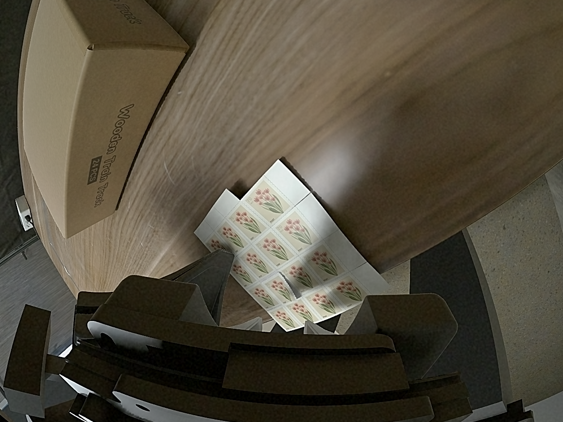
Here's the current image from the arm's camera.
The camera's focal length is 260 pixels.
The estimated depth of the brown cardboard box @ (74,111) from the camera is 4 inches.
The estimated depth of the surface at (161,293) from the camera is 2 inches.
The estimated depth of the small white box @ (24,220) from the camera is 24 inches.
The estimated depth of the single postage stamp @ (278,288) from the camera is 7 inches.
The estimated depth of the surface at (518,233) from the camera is 29 inches.
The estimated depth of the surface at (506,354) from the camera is 37 inches.
